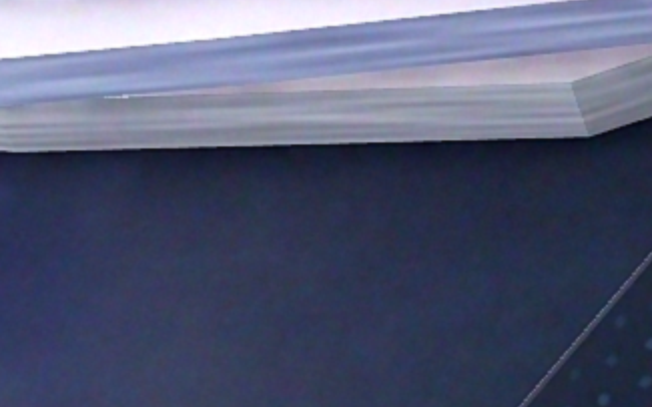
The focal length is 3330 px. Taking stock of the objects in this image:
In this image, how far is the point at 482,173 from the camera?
48.5 cm

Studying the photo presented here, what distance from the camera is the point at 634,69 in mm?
475

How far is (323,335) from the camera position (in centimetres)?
47.4

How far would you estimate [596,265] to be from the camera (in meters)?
0.468

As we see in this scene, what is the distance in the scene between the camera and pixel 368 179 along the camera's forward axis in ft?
1.609

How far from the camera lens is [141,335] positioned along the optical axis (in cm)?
48.4

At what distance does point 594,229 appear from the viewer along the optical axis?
0.472 meters

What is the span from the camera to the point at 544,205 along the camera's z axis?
0.478 metres

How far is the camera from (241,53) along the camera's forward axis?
0.472 m

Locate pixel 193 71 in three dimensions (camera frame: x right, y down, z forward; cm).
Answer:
(-1.9, -1.9, 47.7)
